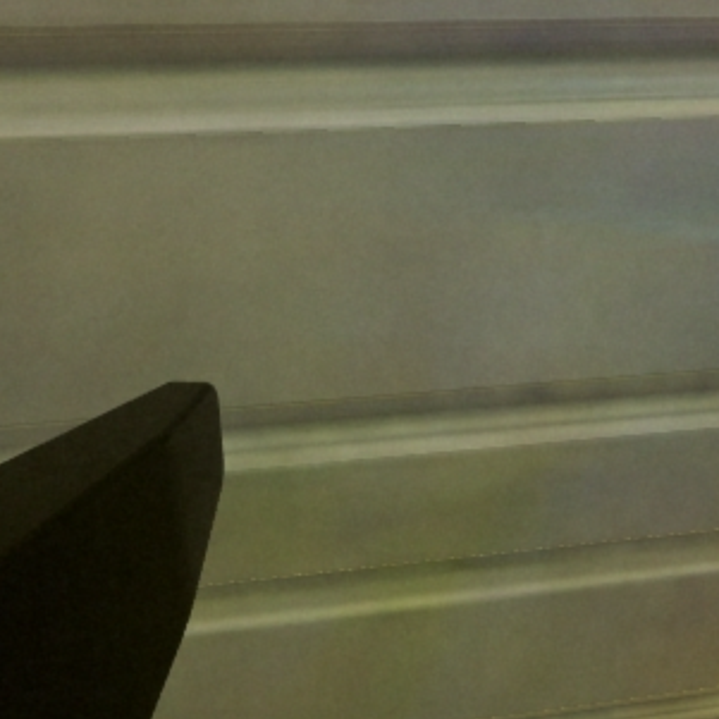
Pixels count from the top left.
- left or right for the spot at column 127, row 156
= left
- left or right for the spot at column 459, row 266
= left
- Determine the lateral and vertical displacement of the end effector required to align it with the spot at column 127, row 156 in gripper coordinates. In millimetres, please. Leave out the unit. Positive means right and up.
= [-154, -72]
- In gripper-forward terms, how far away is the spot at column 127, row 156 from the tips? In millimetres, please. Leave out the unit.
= 336
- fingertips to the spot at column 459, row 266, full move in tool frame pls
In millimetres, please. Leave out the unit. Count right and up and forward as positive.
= [-33, -137, 390]
